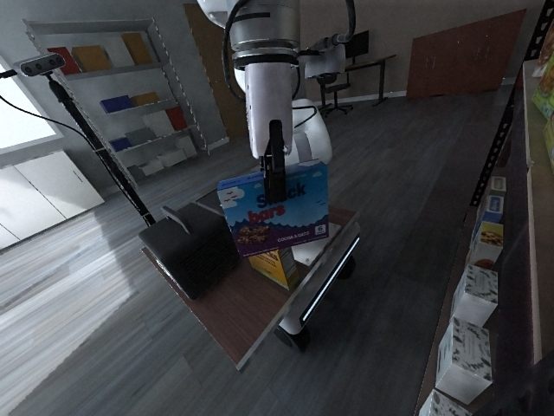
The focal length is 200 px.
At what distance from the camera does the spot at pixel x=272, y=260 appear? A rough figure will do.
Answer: The spot at pixel x=272, y=260 appears at a camera distance of 50 cm.
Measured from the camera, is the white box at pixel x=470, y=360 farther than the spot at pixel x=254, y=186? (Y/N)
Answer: Y
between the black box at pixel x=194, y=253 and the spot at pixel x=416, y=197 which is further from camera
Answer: Looking at the black box at pixel x=194, y=253 and the spot at pixel x=416, y=197, the one further back is the spot at pixel x=416, y=197.
